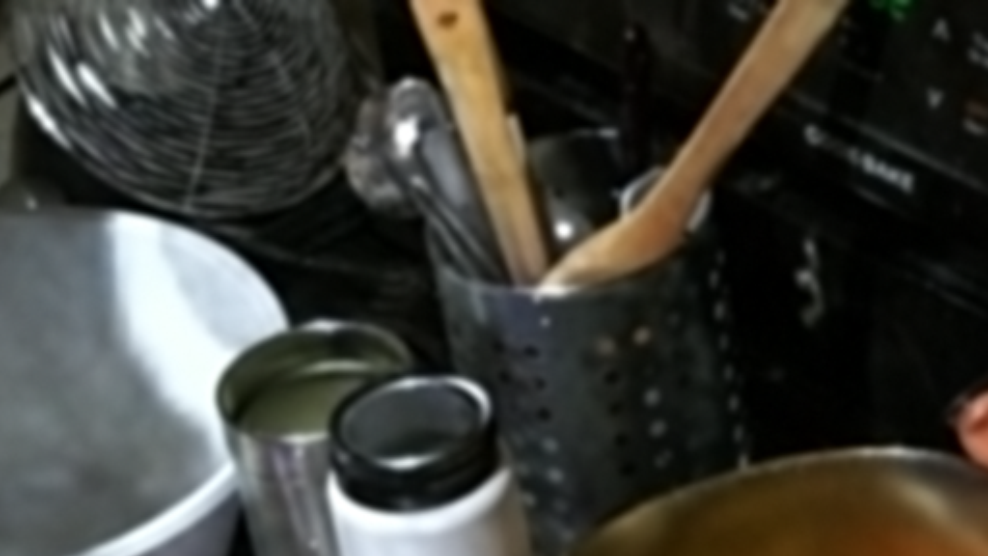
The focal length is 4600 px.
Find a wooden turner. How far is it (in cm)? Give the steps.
Pixel: (506, 178)
Opposite edges: (465, 147), (518, 127)
Span in pixels = √((518 - 465)² + (147 - 127)²) = 57 px
Real span ≈ 2.3 cm
Distance from the camera = focal length × real span / span in pixels = 4600 × 2.3 / 57 = 185.6 cm
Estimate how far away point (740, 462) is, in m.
1.937
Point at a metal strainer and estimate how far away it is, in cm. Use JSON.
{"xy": [354, 85], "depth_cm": 189.0}
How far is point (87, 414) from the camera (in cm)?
204.8
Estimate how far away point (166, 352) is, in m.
2.013
